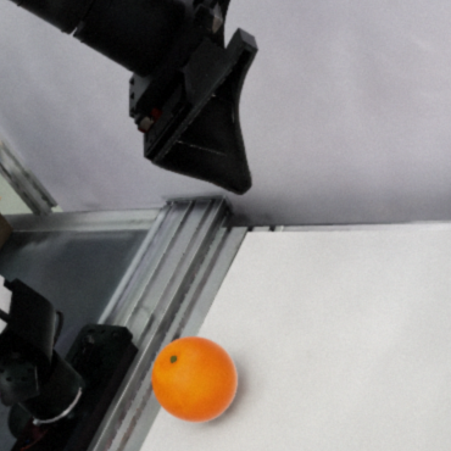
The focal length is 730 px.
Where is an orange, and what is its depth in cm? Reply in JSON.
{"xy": [207, 377], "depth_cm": 63.5}
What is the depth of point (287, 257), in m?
0.773
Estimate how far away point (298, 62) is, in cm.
70.7
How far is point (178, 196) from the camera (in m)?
0.957
